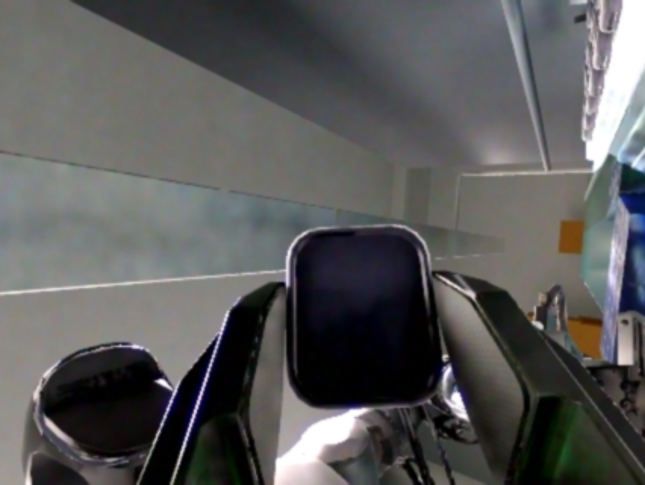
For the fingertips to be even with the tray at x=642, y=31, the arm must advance 11.7 centimetres.
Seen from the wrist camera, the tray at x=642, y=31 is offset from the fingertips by 14.7 centimetres right.
